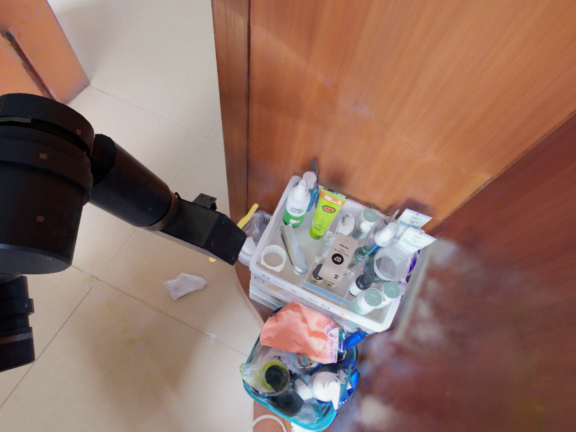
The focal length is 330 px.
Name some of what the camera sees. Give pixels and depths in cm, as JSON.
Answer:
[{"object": "white scrap", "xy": [185, 282], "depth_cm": 94.2}, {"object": "white pump bottle", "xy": [322, 386], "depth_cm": 59.3}, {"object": "orange cloth", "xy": [297, 319], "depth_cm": 65.2}]

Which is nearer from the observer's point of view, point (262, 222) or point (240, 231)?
point (240, 231)

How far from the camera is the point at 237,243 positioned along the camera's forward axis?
393 mm

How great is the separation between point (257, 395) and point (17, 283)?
452 millimetres

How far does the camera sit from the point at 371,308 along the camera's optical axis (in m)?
0.533

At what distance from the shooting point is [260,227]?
2.713 ft

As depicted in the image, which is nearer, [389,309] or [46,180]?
[46,180]

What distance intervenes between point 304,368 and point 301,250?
262mm

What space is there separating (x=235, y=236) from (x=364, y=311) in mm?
293

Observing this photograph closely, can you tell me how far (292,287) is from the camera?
592 millimetres

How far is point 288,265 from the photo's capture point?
2.035ft

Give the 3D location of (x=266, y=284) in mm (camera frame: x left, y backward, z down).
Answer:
(44, -651, 137)

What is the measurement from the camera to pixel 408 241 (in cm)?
54.7

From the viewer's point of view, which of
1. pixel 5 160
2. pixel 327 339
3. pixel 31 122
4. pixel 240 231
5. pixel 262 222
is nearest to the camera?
pixel 5 160

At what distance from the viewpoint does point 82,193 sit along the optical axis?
0.228 metres

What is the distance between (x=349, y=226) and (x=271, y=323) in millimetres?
237

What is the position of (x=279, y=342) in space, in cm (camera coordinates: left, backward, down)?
(1.5, -63.4, 24.6)

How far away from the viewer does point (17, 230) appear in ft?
0.600
